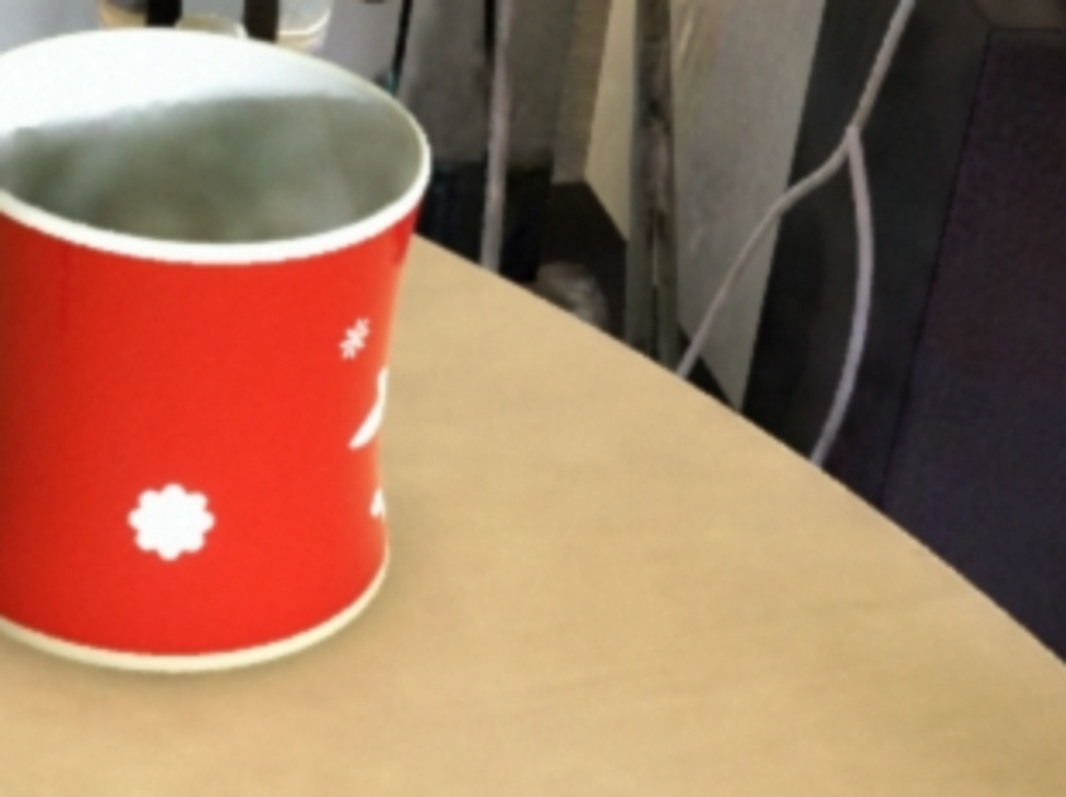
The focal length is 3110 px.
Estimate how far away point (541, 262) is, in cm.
231.6
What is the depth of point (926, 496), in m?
1.625
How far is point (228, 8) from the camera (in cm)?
207.4
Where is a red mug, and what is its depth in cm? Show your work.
Pixel: (183, 204)
Opposite edges: (159, 669), (187, 17)
Apparent size = sqrt((187 - 159)^2 + (669 - 17)^2) = 653 px
Real size: about 13.2 cm
Distance from the camera = focal length * real size / apparent size = 3110 * 13.2 / 653 = 62.9 cm
